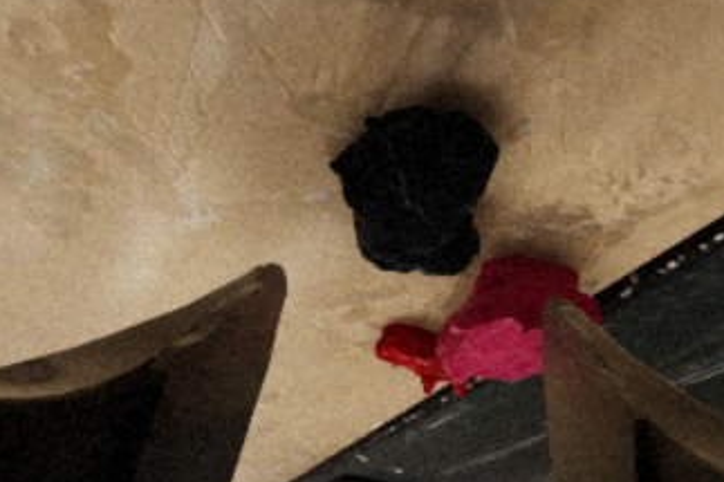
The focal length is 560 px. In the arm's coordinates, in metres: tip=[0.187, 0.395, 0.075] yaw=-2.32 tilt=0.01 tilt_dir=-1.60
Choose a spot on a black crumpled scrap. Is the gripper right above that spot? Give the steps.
Black crumpled scrap: at (393, 187)
Spot straight below the gripper: (420, 213)
Error right in the image ≈ -0.008 m
Error up in the image ≈ 0.009 m
Image right, in the arm's axes = (cos(yaw), sin(yaw)) = (cos(-2.32), sin(-2.32)) = (-0.681, -0.732)
Image up, in the arm's axes = (-sin(yaw), cos(yaw)) = (0.732, -0.681)
Move = error right × image right + error up × image up = -0.008 × (-0.681, -0.732) + 0.009 × (0.732, -0.681) = (0.012, 0.000) m
Target = tip + move = (0.187, 0.395) + (0.012, 0.000) = (0.199, 0.395) m
Length of the move = √(0.012² + 0.000²) = 0.012 m
Lined up (within 0.02 m)? 0.012 < 0.02, so yes
